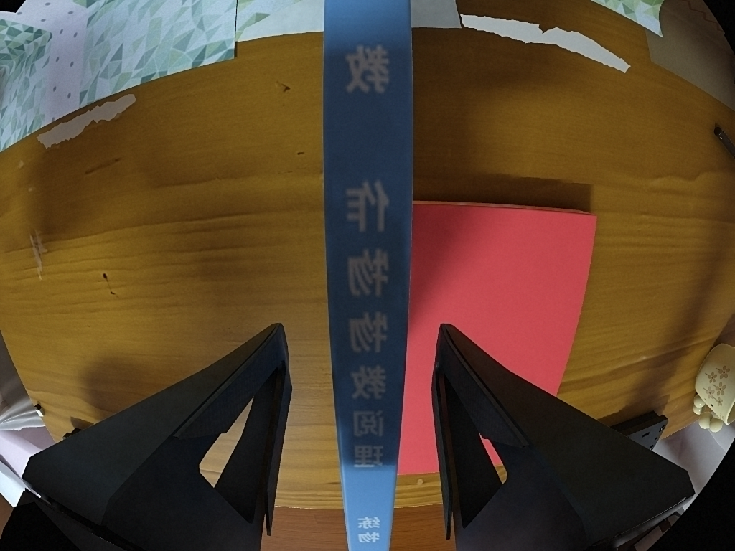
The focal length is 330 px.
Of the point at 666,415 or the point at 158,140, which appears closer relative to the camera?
the point at 158,140

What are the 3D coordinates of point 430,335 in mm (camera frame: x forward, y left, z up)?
(217, -43, -41)

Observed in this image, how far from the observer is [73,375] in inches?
10.42

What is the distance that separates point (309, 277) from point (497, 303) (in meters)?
0.133

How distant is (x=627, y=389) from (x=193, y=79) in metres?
0.512

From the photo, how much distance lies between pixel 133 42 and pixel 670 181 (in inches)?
19.04

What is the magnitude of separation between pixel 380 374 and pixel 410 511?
6.058 feet

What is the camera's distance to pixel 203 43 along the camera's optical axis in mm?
172

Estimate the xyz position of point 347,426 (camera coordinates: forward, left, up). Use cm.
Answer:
(7.1, 0.5, -3.5)

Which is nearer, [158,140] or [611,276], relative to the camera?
[158,140]

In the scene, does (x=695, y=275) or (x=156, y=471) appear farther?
(x=695, y=275)

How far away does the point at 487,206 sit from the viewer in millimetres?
191

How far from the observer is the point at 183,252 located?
22.3 cm

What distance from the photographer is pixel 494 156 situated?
0.204m

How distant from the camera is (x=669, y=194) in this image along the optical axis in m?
0.208

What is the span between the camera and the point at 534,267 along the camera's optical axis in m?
0.203

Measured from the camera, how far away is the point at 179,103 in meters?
0.188
